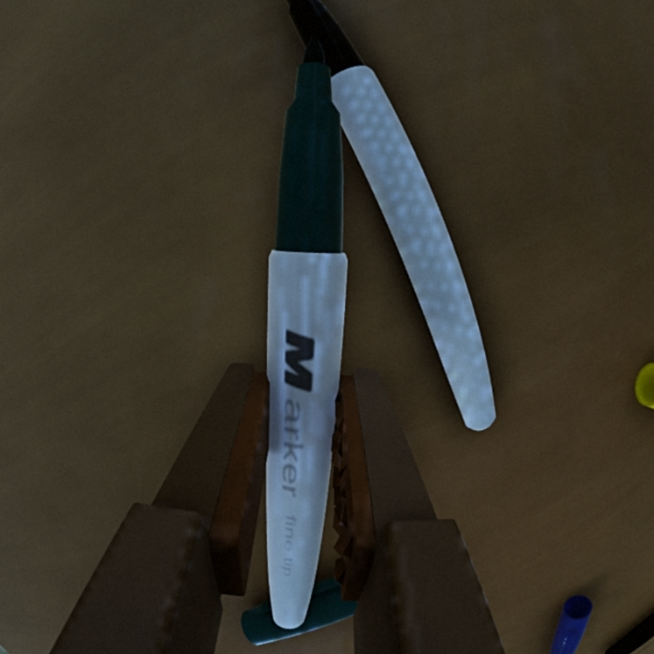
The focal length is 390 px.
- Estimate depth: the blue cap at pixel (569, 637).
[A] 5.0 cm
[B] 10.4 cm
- [B]
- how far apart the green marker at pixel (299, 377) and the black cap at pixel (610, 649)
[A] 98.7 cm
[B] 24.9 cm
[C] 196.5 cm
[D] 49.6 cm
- [B]
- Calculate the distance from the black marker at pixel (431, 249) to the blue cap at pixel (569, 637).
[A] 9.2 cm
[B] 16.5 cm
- [B]
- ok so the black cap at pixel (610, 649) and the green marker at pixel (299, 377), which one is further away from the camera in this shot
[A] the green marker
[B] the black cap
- [B]
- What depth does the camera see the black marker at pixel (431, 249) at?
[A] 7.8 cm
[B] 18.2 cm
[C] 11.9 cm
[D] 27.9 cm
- [A]
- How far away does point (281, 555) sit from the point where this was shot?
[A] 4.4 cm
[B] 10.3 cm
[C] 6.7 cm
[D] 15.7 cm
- [C]
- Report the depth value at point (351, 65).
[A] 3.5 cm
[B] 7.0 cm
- [B]
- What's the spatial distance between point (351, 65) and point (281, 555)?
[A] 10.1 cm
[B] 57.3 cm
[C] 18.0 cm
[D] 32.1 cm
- [A]
